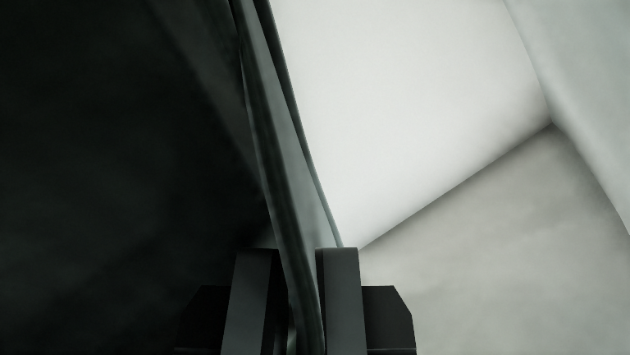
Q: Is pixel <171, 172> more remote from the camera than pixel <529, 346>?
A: Nope.
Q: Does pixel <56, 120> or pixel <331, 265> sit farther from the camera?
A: Pixel <331, 265>.
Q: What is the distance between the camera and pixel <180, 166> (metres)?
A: 0.101 m.
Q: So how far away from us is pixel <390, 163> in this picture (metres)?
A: 0.195 m.
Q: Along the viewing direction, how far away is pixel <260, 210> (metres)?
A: 0.126 m.
